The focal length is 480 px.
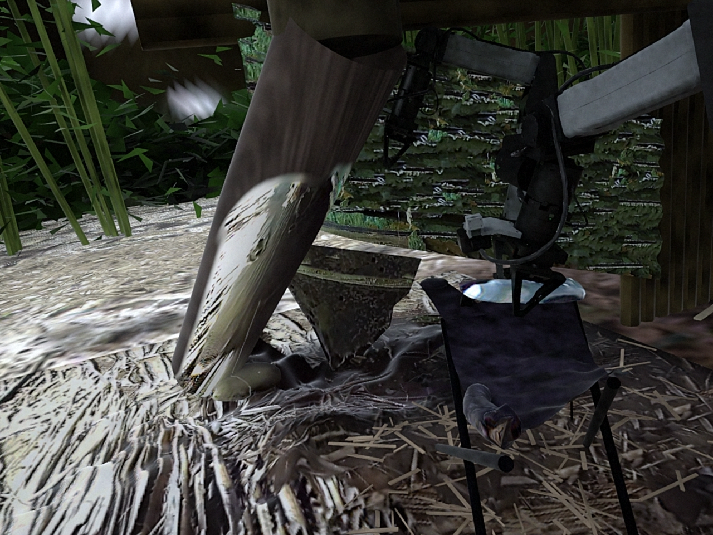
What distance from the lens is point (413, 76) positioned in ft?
3.144

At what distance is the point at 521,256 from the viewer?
62.4 centimetres

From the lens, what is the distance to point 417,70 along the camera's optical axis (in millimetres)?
955

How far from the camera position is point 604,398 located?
655mm

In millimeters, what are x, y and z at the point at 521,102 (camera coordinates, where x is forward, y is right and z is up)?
(976, 339, 338)

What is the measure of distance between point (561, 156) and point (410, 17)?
600mm

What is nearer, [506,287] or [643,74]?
[643,74]

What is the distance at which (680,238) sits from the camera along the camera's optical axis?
1540 mm

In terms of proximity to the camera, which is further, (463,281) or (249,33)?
(249,33)

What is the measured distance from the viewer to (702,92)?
144.6cm

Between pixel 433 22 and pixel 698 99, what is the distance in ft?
3.225

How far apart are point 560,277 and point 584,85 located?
0.757 ft

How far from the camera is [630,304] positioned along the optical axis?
5.026ft

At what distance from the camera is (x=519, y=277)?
621 millimetres

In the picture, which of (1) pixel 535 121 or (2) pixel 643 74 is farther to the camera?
(1) pixel 535 121

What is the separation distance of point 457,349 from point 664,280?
1150 millimetres

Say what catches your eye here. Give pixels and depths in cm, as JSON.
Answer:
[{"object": "folding stool", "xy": [492, 351], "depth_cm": 77.9}]

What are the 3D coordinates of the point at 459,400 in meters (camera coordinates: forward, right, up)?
(0.802, 0.174, -0.225)
